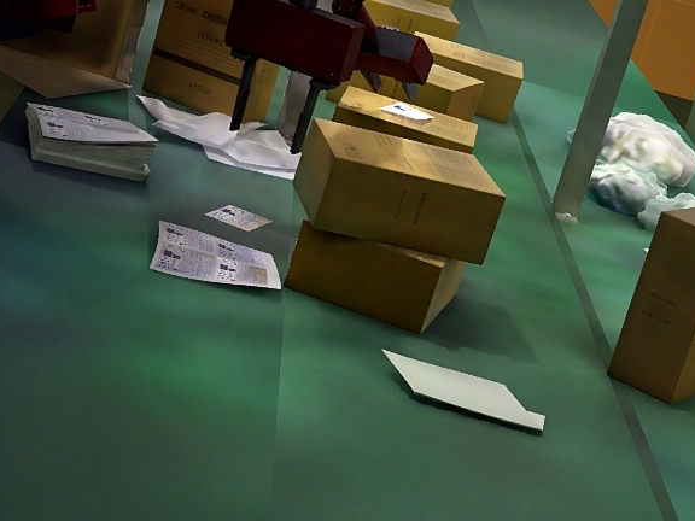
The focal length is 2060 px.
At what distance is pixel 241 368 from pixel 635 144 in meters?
1.611

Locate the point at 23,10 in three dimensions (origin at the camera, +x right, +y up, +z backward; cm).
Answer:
(-33.0, 25.5, -210.2)

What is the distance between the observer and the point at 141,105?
3.079 m

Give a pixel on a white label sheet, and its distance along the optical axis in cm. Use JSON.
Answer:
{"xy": [274, 274], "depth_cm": 242.4}

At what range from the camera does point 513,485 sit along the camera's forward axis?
2.014 m

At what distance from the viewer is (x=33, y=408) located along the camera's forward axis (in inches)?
73.28

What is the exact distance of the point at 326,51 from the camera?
2.542m

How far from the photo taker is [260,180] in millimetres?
2857

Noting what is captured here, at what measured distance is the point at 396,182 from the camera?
236.1cm

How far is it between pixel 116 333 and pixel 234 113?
576mm

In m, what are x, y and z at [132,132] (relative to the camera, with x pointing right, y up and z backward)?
(-0.285, 0.170, -2.724)

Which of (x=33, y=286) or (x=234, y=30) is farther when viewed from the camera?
(x=234, y=30)

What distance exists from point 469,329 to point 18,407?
0.756 metres

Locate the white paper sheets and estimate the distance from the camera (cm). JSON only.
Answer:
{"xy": [211, 135], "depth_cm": 295.6}

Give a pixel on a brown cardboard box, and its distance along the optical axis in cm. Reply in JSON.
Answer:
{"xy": [364, 185], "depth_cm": 235.6}

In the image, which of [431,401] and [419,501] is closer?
[419,501]

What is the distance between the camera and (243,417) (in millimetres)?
1984

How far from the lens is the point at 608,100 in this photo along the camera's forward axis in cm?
311.4

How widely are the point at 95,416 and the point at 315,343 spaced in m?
0.425

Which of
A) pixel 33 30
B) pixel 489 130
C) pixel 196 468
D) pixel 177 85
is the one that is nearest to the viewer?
pixel 196 468

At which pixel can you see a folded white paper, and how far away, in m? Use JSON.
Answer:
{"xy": [441, 388], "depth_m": 2.186}
